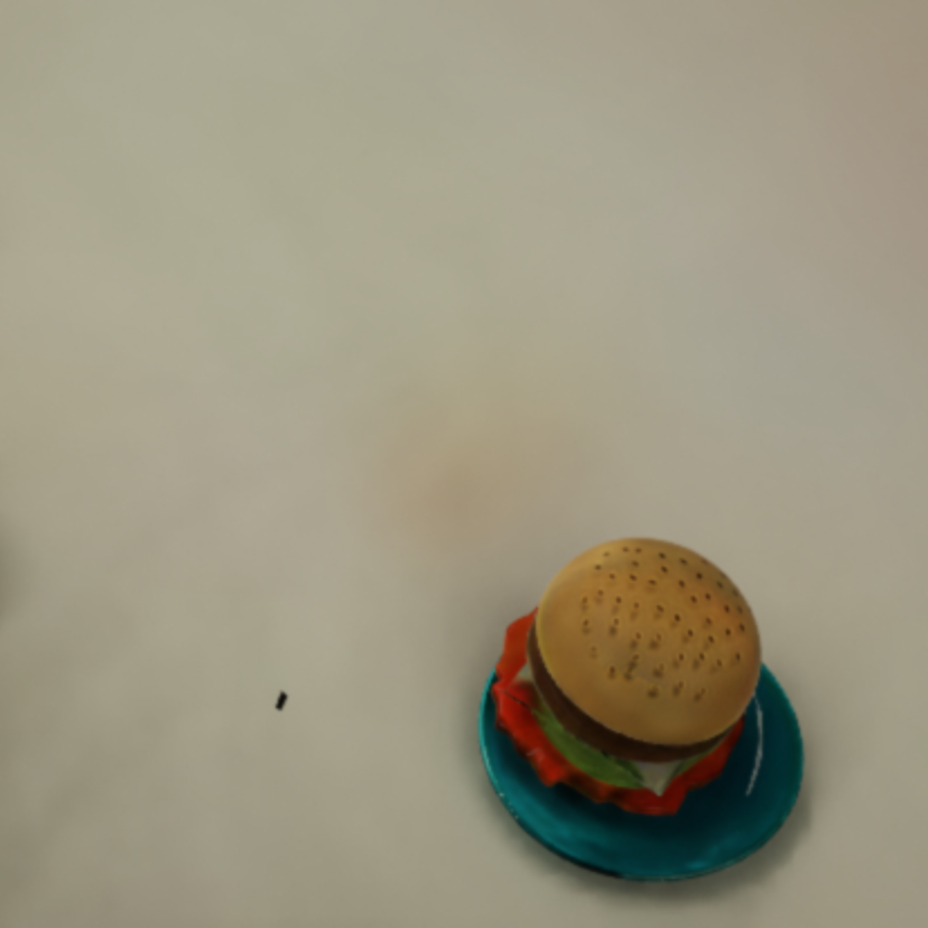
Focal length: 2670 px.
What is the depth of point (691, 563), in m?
0.787
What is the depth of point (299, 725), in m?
0.806
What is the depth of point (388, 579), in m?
0.847
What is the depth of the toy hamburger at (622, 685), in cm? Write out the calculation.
Physical size: about 7.9 cm
Opposite edges: (587, 797), (668, 542)
Size in the image = sqrt((668 - 587)^2 + (797 - 542)^2) = 268 px
Depth = focal length * physical size / size in the image = 2670 * 7.9 / 268 = 78.7 cm
